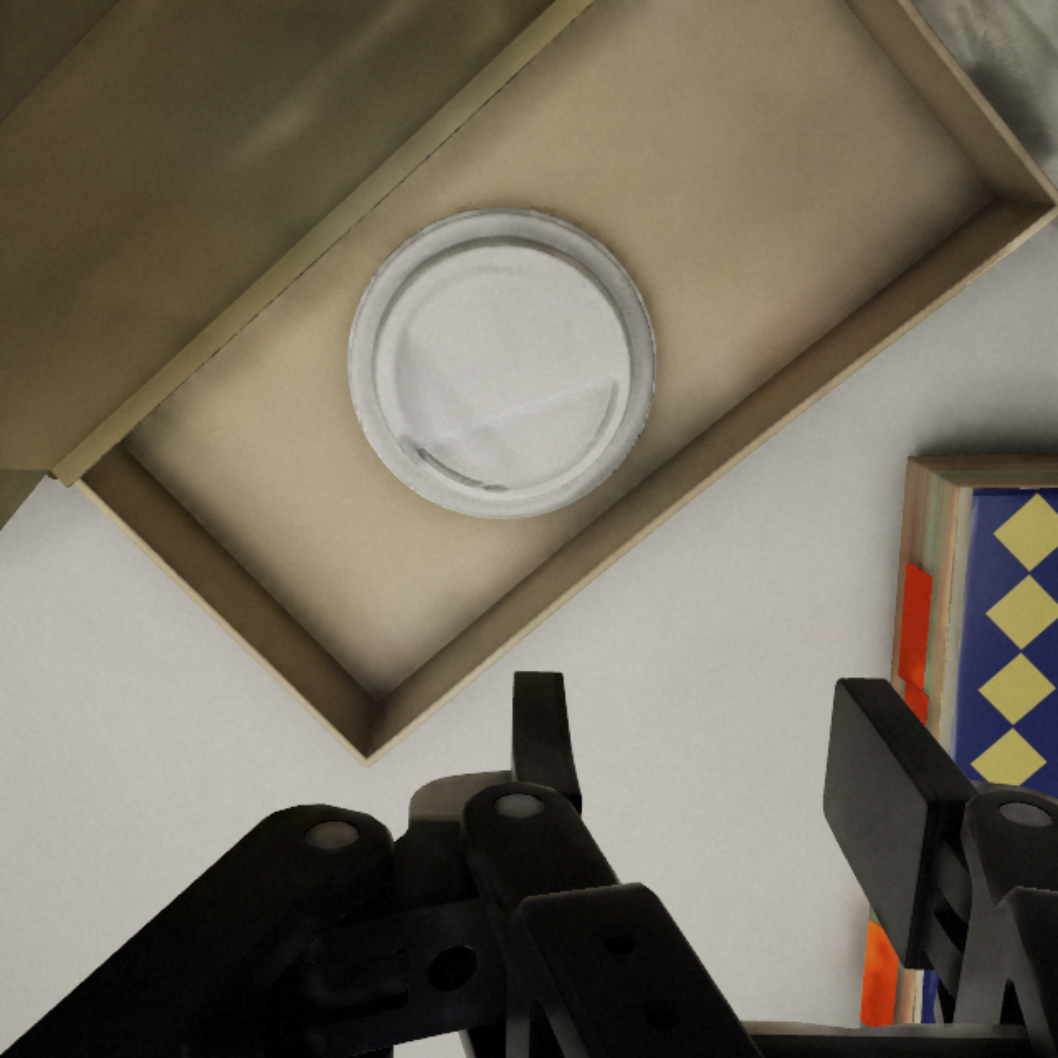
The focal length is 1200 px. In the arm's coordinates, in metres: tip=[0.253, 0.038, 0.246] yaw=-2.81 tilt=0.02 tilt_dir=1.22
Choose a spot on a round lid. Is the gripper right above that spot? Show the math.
Round lid: pixel (486, 394)
Spot straight below the gripper: (594, 446)
Offset right in the image ≈ -0.032 m
Offset up in the image ≈ 0.014 m
Image right, in the arm's axes = (cos(yaw), sin(yaw)) = (cos(-2.81), sin(-2.81)) = (-0.946, -0.326)
Image up, in the arm's axes = (-sin(yaw), cos(yaw)) = (0.326, -0.946)
Move = offset right × image right + offset up × image up = -0.032 × (-0.946, -0.326) + 0.014 × (0.326, -0.946) = (0.035, -0.003) m
New position = tip + move = (0.253, 0.038) + (0.035, -0.003) = (0.288, 0.035) m
Length of the move = √(0.035² + (-0.003)²) = 0.035 m
Lined up (within 0.02 m)? 0.035 ≥ 0.02, so no
